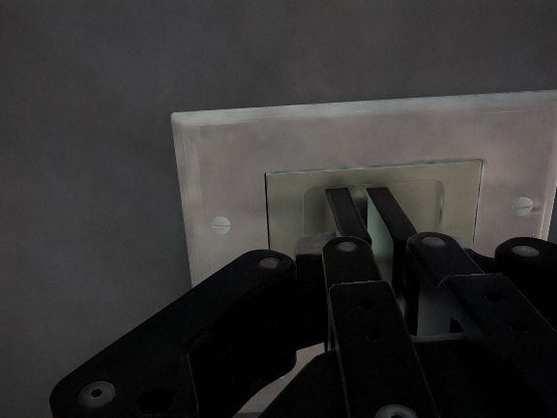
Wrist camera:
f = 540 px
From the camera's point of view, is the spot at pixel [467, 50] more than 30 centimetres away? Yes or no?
No
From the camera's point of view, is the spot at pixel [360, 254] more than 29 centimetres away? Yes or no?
No
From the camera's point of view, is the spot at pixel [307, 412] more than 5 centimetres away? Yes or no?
Yes
